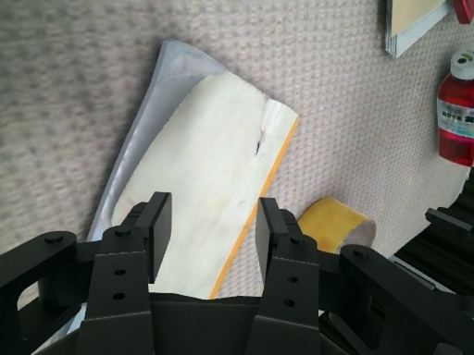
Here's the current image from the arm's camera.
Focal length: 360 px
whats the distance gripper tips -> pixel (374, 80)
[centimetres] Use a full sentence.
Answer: Pixel (374, 80) sits 28.9 cm from the gripper's fingertips.
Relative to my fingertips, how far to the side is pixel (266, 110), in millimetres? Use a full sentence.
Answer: Seen from the wrist camera, pixel (266, 110) is offset from the fingertips by 35 mm to the right.
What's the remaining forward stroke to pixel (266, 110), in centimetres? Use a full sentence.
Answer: The forward offset of pixel (266, 110) from the gripper's fingertips along the tool axis is 12.7 cm.
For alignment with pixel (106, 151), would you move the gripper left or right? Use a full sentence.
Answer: To grasp pixel (106, 151), the jaws have to slide left.
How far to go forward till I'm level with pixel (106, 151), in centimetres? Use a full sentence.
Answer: The axial distance from the jaws to pixel (106, 151) is 6.7 cm.
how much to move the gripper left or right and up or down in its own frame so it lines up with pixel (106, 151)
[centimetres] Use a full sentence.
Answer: The alignment correction needed for pixel (106, 151) in the gripper's own frame is 6.6 cm to the left and 1.5 cm up.
